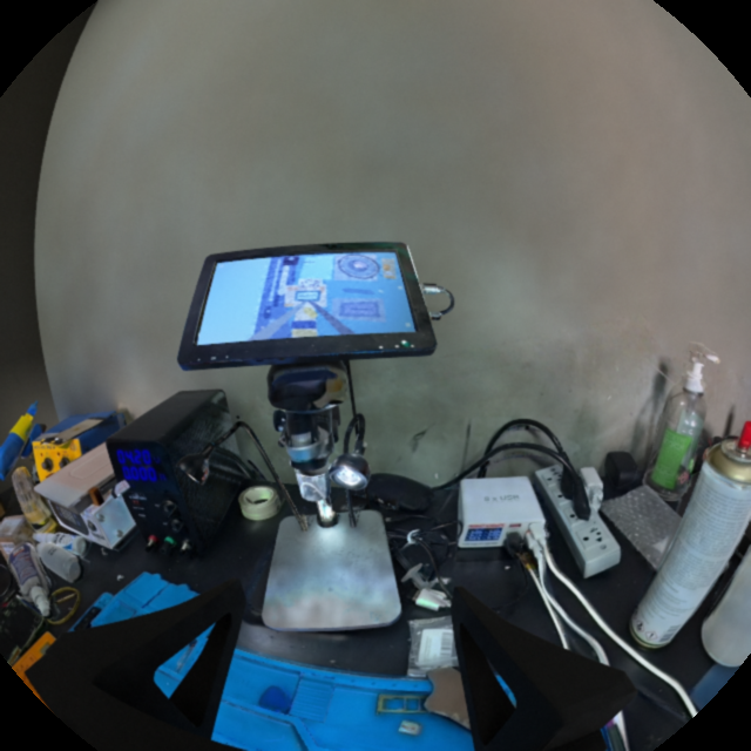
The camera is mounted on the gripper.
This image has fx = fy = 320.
Operator: Is the white aerosol can at <702, 529> less than 160 mm from the gripper's fingertips?
a. No b. Yes
Robot: a. No
Operator: Up or down, going by the wrist camera, to point the end effector at the microscope at <311, 291>?
a. up b. down
Robot: a. up
Operator: How far forward along the tool axis does the point at <403, 699> sit relative to the gripper's fingertips in millimetres?
Robot: 23 mm
Operator: Tell me the gap between the fingertips and the black power adapter at <620, 467>.
a. 635 mm b. 951 mm c. 424 mm
Robot: c. 424 mm
Operator: To point the jaws dead-on at the point at <403, 699>, how much should they move horizontally and vertically in the gripper frame?
a. 31 mm right / 144 mm up b. 31 mm right / 144 mm down c. 31 mm left / 144 mm down d. 31 mm left / 144 mm up
Robot: b. 31 mm right / 144 mm down
Operator: fingertips to the white usb charging station at <484, 527> under 500 mm?
a. No b. Yes
Robot: b. Yes
